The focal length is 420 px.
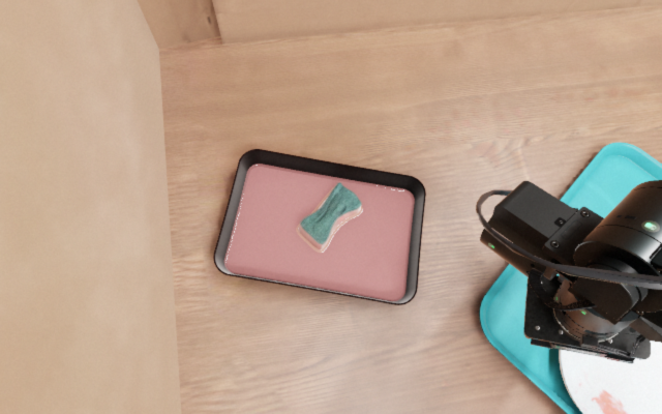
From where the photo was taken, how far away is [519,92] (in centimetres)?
72.2

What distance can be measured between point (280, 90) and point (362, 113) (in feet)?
0.455

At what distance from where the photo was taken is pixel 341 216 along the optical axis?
59.6cm

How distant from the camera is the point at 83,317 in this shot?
31.4cm

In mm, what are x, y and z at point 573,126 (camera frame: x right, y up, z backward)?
(403, 133, -704)

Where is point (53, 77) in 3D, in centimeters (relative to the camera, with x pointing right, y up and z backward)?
(-21.3, 9.9, -32.5)

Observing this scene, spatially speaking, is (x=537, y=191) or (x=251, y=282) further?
(x=251, y=282)

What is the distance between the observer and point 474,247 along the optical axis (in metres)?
0.619

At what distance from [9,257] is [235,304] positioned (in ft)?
1.141

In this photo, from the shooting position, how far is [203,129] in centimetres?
65.8

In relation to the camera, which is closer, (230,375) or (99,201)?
(99,201)

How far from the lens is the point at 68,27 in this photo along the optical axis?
1.203ft

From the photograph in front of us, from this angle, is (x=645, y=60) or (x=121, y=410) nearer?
(x=121, y=410)

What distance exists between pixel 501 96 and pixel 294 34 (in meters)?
0.366

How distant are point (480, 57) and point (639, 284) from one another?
0.610 m

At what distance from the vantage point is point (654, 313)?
0.862 feet

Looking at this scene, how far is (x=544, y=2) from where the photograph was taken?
2.485 feet
